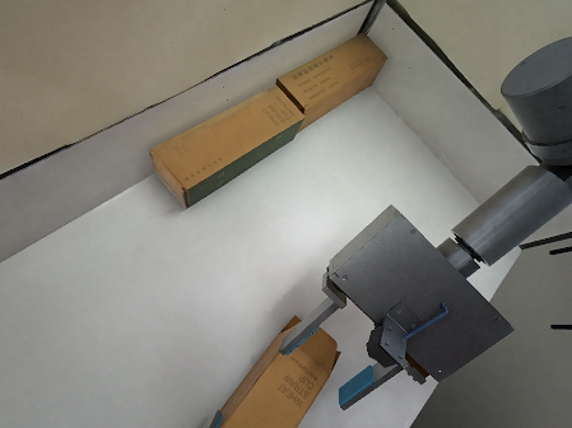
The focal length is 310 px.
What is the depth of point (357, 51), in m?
0.519
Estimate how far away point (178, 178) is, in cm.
37.1
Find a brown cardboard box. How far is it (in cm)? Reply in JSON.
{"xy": [305, 84], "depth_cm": 46.7}
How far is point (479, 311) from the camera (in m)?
0.260
